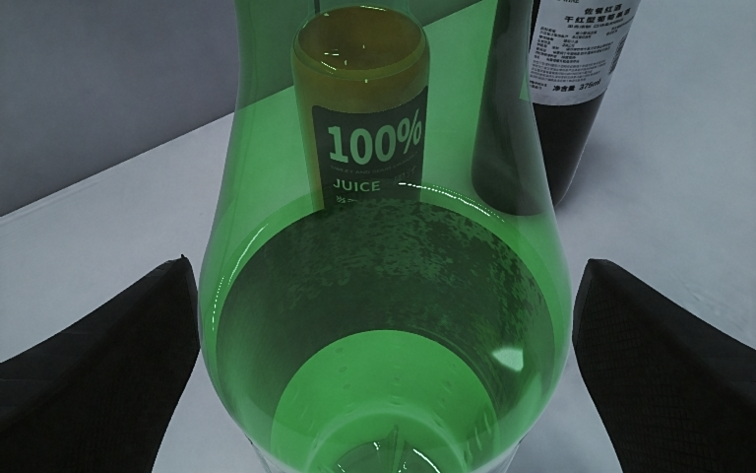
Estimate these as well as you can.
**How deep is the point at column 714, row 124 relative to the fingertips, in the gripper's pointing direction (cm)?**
25.6

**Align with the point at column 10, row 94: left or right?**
left

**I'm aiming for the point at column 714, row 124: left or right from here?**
right

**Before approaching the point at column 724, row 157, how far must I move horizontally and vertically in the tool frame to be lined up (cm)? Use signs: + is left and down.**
[-22.2, 5.4]

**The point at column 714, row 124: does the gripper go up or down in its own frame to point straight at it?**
down

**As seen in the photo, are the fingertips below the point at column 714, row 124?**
yes

